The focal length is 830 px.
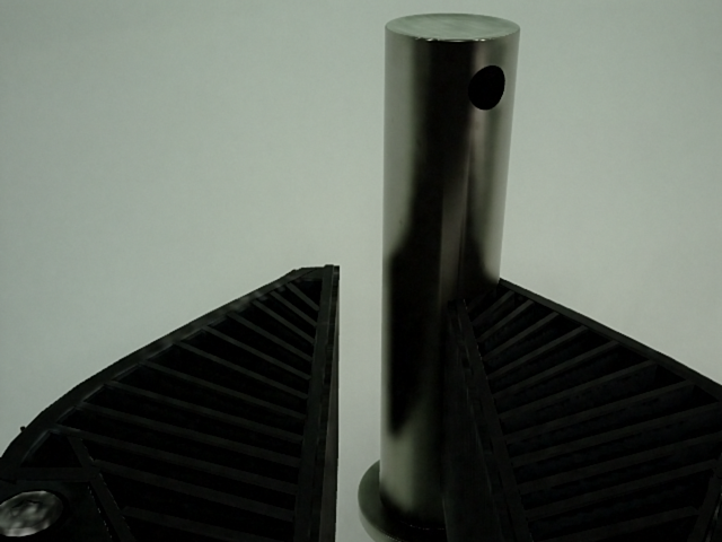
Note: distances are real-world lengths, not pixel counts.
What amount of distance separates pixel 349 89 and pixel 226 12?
3.5cm

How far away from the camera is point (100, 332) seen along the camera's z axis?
17.0 cm

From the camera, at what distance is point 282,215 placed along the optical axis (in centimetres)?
18.0

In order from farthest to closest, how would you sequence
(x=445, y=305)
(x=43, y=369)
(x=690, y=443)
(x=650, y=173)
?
(x=650, y=173) > (x=43, y=369) > (x=445, y=305) > (x=690, y=443)

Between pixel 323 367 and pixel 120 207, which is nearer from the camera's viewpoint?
pixel 323 367

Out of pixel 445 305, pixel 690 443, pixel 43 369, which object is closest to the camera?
pixel 690 443

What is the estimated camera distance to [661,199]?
18.8 centimetres

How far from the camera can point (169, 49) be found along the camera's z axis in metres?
0.191

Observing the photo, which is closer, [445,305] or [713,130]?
[445,305]

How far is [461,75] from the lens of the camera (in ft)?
0.257

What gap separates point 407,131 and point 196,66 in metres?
0.120

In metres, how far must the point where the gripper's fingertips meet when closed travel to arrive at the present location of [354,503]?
0.070

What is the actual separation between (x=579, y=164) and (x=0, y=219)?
12.7 centimetres

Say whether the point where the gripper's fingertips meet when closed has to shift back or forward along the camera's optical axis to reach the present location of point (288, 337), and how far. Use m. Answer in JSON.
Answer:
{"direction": "back", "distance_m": 0.020}

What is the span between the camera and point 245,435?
0.067m

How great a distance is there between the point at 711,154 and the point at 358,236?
0.279 feet

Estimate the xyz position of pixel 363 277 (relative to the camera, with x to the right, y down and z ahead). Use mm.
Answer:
(1, 1, 177)

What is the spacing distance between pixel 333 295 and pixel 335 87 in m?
0.109

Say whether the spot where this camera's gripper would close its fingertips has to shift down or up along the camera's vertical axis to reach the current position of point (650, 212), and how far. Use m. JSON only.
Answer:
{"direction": "up", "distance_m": 0.024}

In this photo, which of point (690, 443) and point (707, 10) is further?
point (707, 10)

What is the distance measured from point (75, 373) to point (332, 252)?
5.8 centimetres

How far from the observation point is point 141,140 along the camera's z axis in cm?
18.3

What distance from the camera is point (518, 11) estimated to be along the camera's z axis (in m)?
0.201

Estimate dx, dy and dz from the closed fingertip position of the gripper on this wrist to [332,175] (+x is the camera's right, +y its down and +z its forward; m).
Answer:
(-0.015, -0.032, 0.081)

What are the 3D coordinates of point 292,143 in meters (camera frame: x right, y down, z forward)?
(-0.015, -0.028, 0.186)

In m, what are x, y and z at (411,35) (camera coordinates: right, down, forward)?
(0.005, -0.022, 0.078)

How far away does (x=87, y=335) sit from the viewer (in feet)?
0.555
